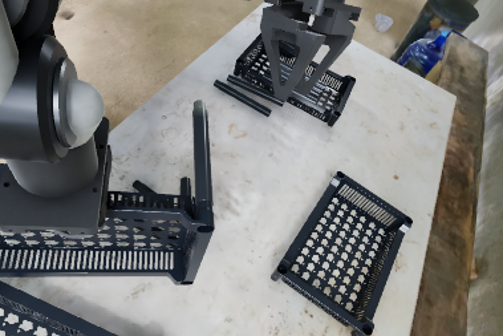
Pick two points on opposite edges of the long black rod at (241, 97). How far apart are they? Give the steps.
Actual size ≈ 13.9 cm
Endpoints: (214, 82), (270, 113)
Size in pixels = √((270 − 214)² + (113 − 82)²) = 64 px
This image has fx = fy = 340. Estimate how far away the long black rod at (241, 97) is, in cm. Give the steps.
Depth = focal length × actual size ÷ size in pixels = 340 × 13.9 ÷ 64 = 73.8 cm
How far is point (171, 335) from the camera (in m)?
0.462
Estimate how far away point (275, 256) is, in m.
0.565
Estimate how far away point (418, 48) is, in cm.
176.3
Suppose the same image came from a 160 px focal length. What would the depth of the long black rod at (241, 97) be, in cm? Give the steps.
Depth = focal length × actual size ÷ size in pixels = 160 × 13.9 ÷ 64 = 34.8 cm
